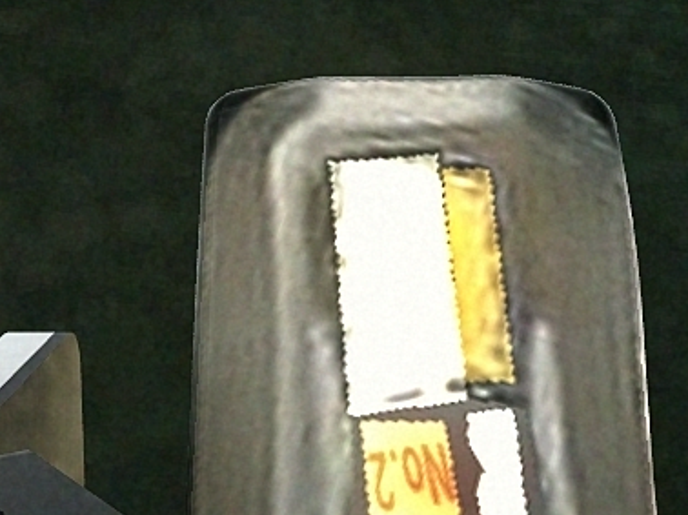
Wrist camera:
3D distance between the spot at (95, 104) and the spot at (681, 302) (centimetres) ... 9
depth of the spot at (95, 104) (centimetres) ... 17
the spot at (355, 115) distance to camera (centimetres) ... 14
